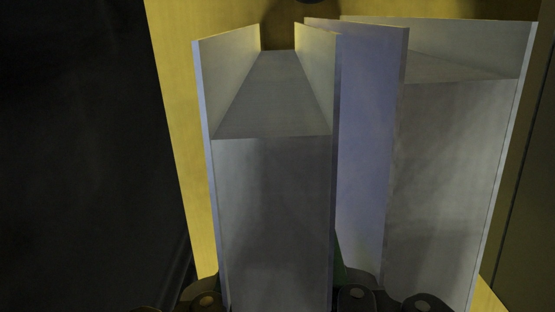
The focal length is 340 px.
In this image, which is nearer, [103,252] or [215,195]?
[215,195]

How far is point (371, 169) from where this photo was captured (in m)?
0.121

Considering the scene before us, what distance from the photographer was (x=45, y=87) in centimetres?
38.6

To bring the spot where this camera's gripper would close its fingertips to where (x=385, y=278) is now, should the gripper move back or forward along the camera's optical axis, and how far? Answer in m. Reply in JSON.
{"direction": "back", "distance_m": 0.038}

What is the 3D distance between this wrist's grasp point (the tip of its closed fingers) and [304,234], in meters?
0.061

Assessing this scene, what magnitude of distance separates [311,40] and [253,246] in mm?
87

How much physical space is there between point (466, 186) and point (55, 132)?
0.464 meters

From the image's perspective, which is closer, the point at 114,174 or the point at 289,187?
the point at 289,187

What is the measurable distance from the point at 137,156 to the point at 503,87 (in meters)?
0.754

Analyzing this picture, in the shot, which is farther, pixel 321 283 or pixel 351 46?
pixel 351 46

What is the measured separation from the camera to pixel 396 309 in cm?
11.0

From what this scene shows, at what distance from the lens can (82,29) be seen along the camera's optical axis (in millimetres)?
500

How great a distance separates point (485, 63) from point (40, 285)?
1.751ft

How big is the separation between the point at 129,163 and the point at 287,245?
2.237ft

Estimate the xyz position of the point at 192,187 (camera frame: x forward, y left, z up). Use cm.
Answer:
(38.2, 9.4, -3.5)

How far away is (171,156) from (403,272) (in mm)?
968

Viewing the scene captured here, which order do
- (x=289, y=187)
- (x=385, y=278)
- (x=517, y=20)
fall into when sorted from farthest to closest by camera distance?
(x=517, y=20), (x=385, y=278), (x=289, y=187)

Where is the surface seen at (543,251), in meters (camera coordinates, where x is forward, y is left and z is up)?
(0.216, -0.167, -0.060)

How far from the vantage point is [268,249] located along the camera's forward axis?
0.101 metres

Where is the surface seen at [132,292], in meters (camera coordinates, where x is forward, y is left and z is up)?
(0.746, 0.315, -0.297)

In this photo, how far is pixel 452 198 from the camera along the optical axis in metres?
0.107

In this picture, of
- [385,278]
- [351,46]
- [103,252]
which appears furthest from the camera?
[103,252]

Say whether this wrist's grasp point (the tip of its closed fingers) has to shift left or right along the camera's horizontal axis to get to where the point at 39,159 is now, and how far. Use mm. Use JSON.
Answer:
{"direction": "left", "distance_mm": 279}

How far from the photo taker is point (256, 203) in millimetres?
95

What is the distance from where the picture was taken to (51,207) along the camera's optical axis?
441 mm

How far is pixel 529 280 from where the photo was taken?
0.230m

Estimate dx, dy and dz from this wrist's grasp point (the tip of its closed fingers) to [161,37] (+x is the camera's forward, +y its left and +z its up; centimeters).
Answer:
(16.3, 10.8, 15.2)
